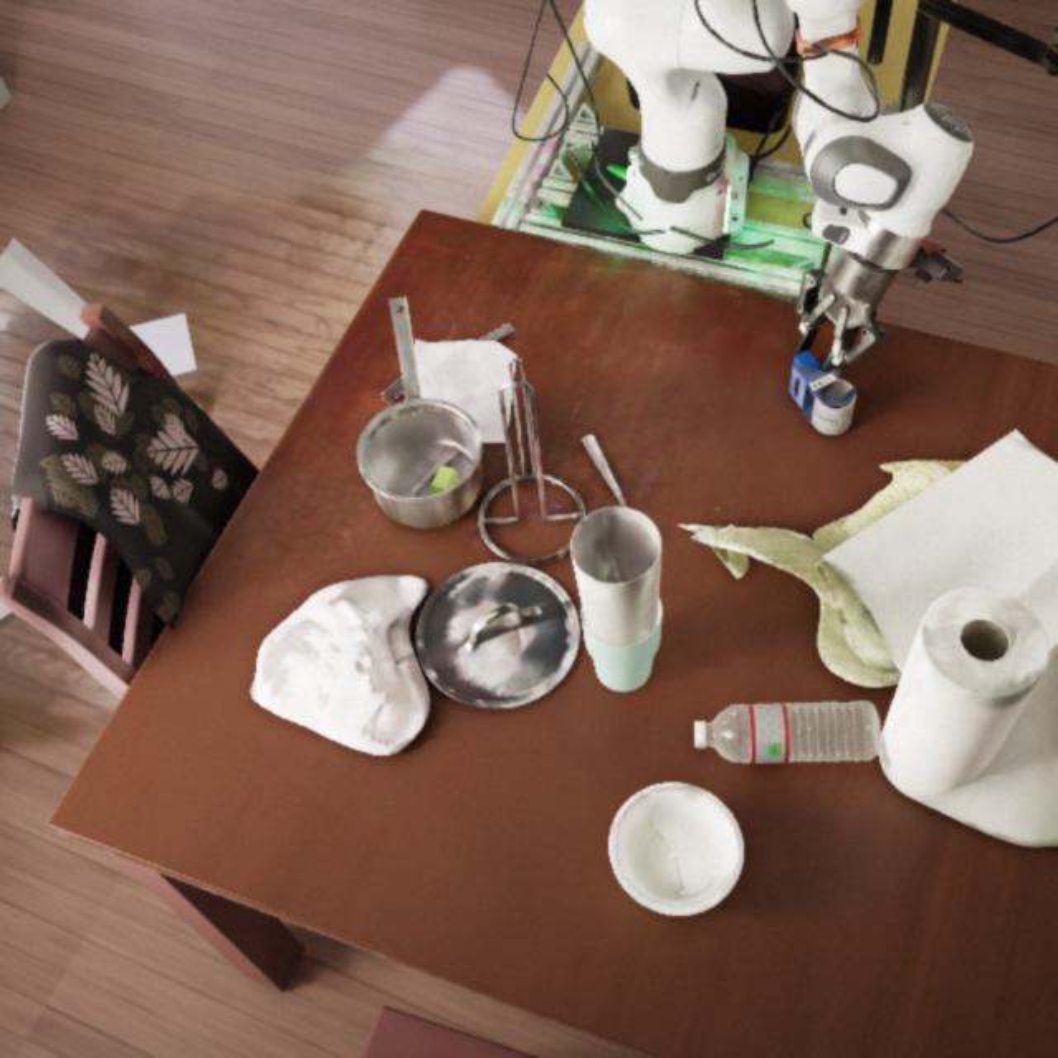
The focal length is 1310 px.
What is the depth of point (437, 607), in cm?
157.8
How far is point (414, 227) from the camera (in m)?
1.92
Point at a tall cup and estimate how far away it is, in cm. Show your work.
Position in the image: (612, 597)
Edge pixels: (575, 576), (659, 576)
Apparent span = 659 - 575 = 84 px
Physical span ~ 8.3 cm
Depth = focal length * physical span / apparent span = 1310 * 8.3 / 84 = 129.4 cm
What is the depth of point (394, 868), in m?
1.42
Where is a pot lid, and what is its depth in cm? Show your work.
Position in the image: (505, 645)
Edge pixels: (416, 635), (580, 635)
Apparent span = 580 - 416 = 164 px
Physical span ~ 19.4 cm
Depth = focal length * physical span / apparent span = 1310 * 19.4 / 164 = 155.0 cm
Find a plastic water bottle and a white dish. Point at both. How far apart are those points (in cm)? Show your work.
Plastic water bottle: pixel (779, 723), depth ~ 140.5 cm
White dish: pixel (701, 863), depth ~ 137.0 cm
Offset across the image ~ 16.7 cm
Depth offset = 140.5 - 137.0 = 3.5 cm
Distance = sqrt(offset across the image**2 + depth offset**2) = sqrt(16.7**2 + 3.5**2) = 17.1 cm
